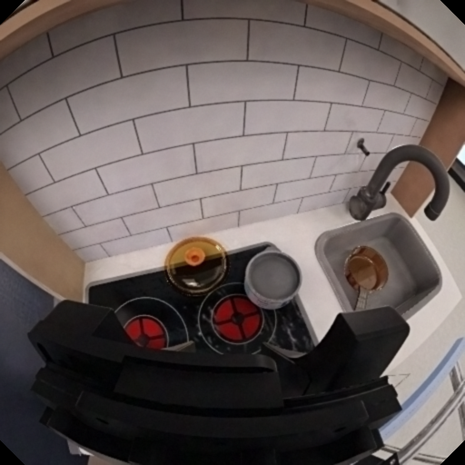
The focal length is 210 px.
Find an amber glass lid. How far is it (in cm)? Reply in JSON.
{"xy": [198, 270], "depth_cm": 25.0}
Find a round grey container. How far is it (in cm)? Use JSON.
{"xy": [273, 289], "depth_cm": 23.4}
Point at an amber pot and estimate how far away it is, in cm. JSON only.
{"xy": [366, 272], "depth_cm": 33.5}
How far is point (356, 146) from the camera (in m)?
0.245
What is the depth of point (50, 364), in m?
0.031
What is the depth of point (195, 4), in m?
0.087
